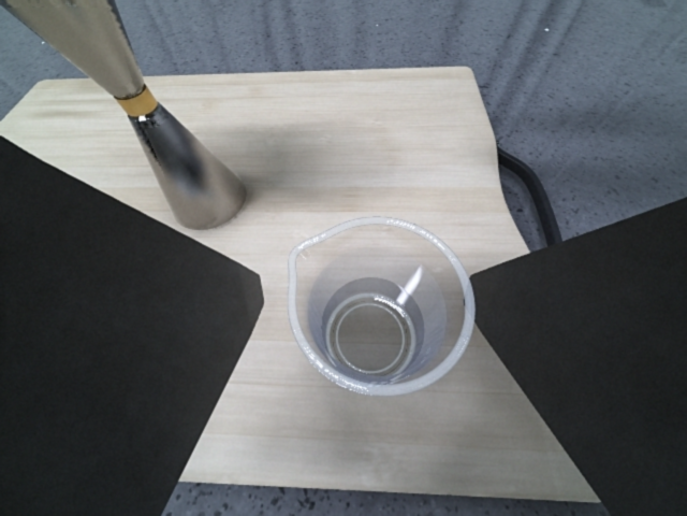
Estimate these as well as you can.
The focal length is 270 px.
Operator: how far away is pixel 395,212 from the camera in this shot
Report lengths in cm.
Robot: 15.6
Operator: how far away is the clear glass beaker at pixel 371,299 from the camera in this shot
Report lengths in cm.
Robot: 10.8
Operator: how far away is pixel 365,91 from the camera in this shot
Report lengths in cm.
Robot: 21.1
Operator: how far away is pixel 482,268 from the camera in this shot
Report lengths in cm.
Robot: 13.8
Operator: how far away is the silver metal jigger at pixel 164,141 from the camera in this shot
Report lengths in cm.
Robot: 11.9
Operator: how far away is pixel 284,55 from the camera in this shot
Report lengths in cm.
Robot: 27.8
